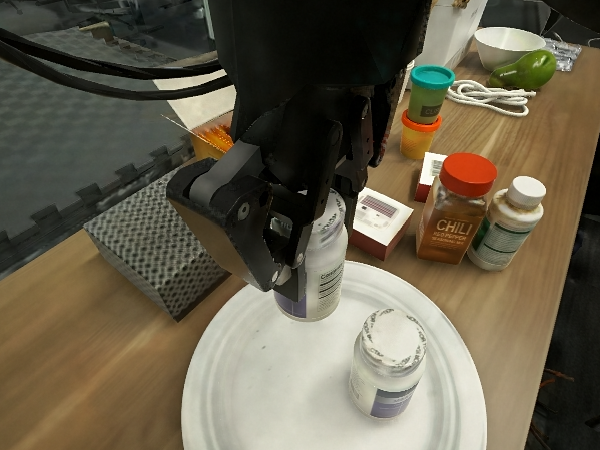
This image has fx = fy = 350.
Q1. From where this photo was taken, how far away is the green avocado at x=529, y=73? I need it in metres. Just the number.
A1. 0.593

Q2. Tell me which of the white bottle at x=390, y=402 and the red lid spice jar at x=455, y=234 sits nearer to the lens.
A2. white bottle

Q3. When you look at this photo, can you tell me which of the two, the point at x=427, y=202 or the point at x=158, y=270, is positioned farther away from the camera that took it?
A3. point at x=427, y=202

Q4. what is distance of the point at x=237, y=413 to the camera
I need it in metres. Just the number.
A4. 0.265

Q5. What distance separates the point at x=459, y=206 from the camera? I need it in metres. Just the number.
A5. 0.302

Q6. Given the point at x=271, y=382 and the point at x=325, y=277, return the one closer to the camera.
A6. point at x=325, y=277

Q7. In this picture, how far from the camera is the point at x=100, y=234? I need it in metres. Just the number.
A7. 0.311

